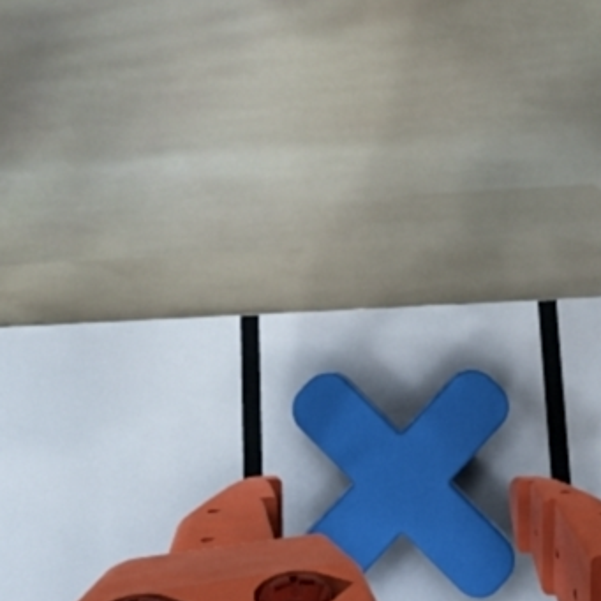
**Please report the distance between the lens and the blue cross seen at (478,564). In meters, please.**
Approx. 0.125 m

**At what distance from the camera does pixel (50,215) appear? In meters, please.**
Approx. 0.155 m

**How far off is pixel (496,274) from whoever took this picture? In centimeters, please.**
Approx. 13.9 cm

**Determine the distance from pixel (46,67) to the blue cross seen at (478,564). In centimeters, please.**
Approx. 13.3 cm

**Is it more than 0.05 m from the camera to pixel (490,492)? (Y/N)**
Y

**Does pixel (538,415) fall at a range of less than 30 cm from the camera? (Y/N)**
Y

